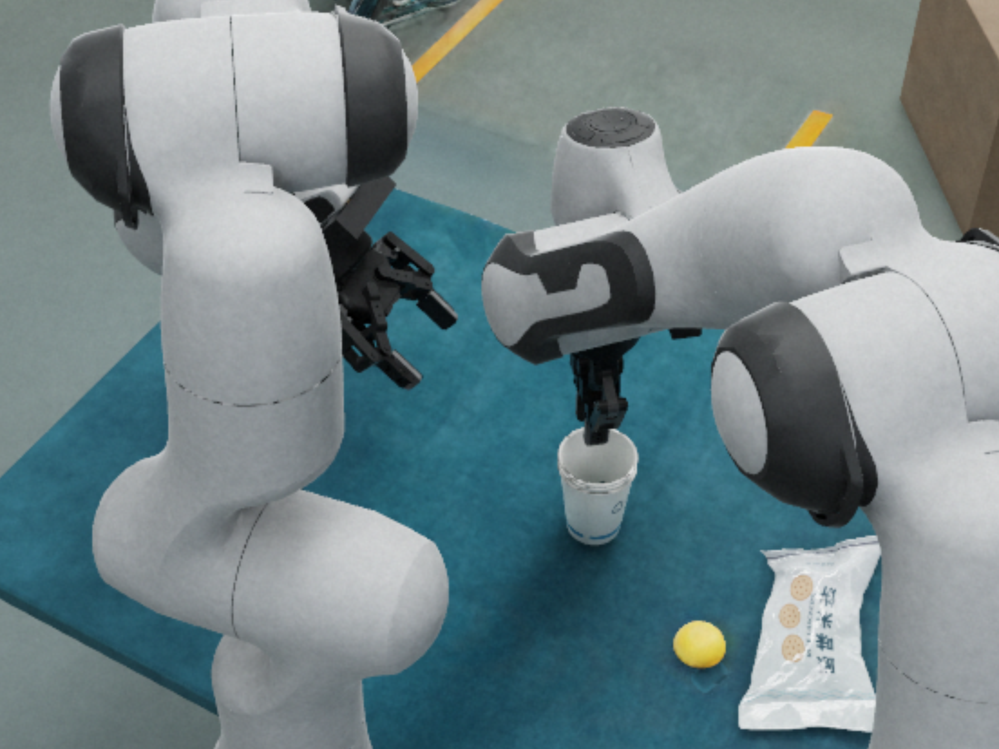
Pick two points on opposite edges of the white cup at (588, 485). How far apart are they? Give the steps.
True size: about 6.1 cm
Endpoints: (563, 484), (629, 488)
Apparent size = sqrt((629 - 563)^2 + (488 - 484)^2) = 66 px
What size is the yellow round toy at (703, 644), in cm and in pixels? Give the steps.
True size: about 4.7 cm
Endpoints: (673, 644), (725, 644)
Apparent size = 725 - 673 = 52 px
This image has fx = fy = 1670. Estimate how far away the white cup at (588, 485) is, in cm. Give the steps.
Distance from the camera = focal length * true size / apparent size = 1670 * 6.1 / 66 = 154.3 cm
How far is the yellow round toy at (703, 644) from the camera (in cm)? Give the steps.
Distance from the camera = focal length * true size / apparent size = 1670 * 4.7 / 52 = 150.9 cm
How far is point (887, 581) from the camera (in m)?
0.871
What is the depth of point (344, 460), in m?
1.680
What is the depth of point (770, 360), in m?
0.849
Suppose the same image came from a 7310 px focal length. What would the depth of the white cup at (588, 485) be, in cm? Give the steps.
Distance from the camera = focal length * true size / apparent size = 7310 * 6.1 / 66 = 675.6 cm
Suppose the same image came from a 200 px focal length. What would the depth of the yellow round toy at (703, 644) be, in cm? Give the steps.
Distance from the camera = focal length * true size / apparent size = 200 * 4.7 / 52 = 18.1 cm
